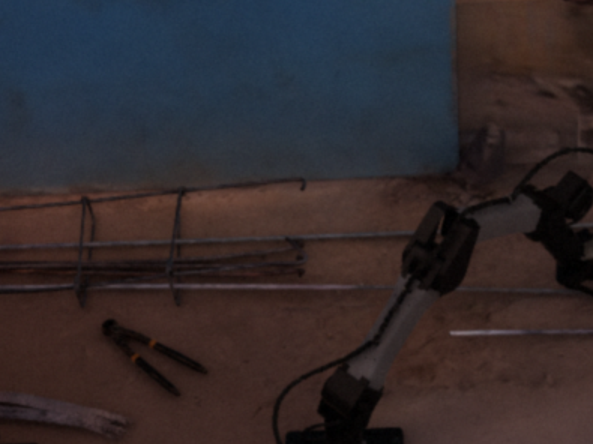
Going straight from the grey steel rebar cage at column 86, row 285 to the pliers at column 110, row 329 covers 0.09 m.
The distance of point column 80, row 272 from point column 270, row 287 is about 0.34 m.
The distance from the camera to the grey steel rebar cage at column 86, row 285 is 4.43 m.
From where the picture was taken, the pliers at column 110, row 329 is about 4.41 m away.
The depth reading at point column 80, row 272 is 4.45 m.
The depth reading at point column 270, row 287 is 4.46 m.
